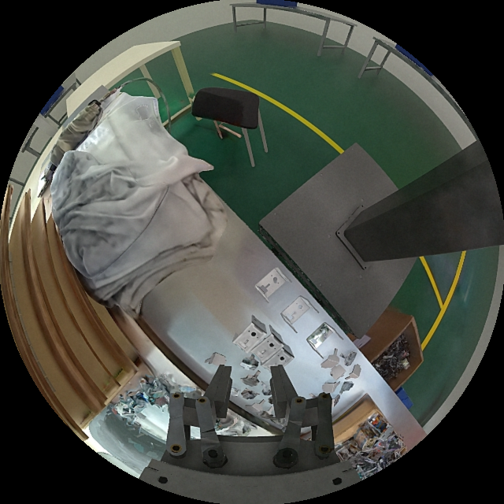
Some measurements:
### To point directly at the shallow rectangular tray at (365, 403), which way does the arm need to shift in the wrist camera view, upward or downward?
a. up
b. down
b

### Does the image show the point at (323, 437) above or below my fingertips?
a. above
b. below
b

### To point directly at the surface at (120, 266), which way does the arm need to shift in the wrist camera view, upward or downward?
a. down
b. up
b

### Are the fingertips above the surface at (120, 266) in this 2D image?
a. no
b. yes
a

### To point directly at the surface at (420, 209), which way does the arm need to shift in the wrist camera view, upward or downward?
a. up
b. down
a

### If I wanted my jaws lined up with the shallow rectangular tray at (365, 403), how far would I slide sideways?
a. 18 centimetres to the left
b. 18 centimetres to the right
b

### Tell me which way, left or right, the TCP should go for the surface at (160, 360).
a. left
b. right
a

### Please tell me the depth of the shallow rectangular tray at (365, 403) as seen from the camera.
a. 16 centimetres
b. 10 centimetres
a

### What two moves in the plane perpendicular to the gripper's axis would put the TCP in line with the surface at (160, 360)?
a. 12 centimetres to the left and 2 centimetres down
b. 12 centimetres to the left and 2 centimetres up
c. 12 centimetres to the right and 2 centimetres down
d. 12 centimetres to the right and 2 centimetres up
a

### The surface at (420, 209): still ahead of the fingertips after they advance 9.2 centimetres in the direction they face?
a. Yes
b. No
b

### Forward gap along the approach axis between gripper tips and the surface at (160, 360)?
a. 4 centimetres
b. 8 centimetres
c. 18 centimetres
a

